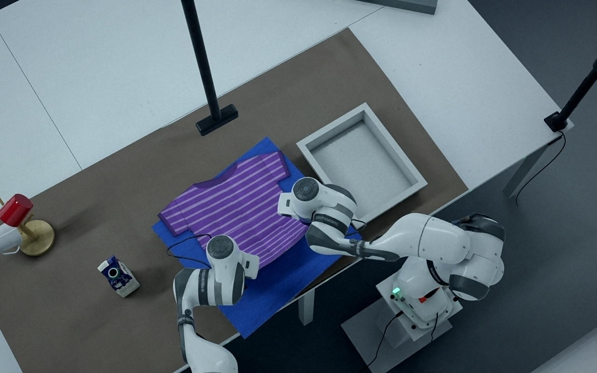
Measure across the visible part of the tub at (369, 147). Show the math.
Real size ≈ 37.2 cm
Edges: (331, 122), (392, 207)
Size in pixels = √((392 - 331)² + (207 - 122)²) = 105 px
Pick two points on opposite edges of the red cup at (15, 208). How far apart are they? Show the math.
Real size ≈ 10.4 cm
Edges: (5, 223), (24, 195)
Size in pixels = √((24 - 5)² + (223 - 195)²) = 34 px
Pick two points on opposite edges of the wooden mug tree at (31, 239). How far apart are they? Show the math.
Real size ≈ 12.5 cm
Edges: (21, 250), (48, 223)
Size in pixels = √((48 - 21)² + (250 - 223)²) = 38 px
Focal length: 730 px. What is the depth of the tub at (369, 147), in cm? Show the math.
Distance = focal length · real size / size in pixels = 730 · 37.2 / 105 = 258.6 cm
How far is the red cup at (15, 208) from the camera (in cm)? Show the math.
Distance = focal length · real size / size in pixels = 730 · 10.4 / 34 = 223.3 cm
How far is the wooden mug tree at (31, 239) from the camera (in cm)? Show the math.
Distance = focal length · real size / size in pixels = 730 · 12.5 / 38 = 240.1 cm
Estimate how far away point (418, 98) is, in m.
2.686
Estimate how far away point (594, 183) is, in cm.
336.5
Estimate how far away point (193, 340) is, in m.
1.797
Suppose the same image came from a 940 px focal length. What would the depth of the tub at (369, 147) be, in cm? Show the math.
Distance = focal length · real size / size in pixels = 940 · 37.2 / 105 = 333.0 cm
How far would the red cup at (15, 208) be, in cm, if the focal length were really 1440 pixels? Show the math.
Distance = focal length · real size / size in pixels = 1440 · 10.4 / 34 = 440.5 cm
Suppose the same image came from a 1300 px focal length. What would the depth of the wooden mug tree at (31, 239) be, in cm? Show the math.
Distance = focal length · real size / size in pixels = 1300 · 12.5 / 38 = 427.6 cm
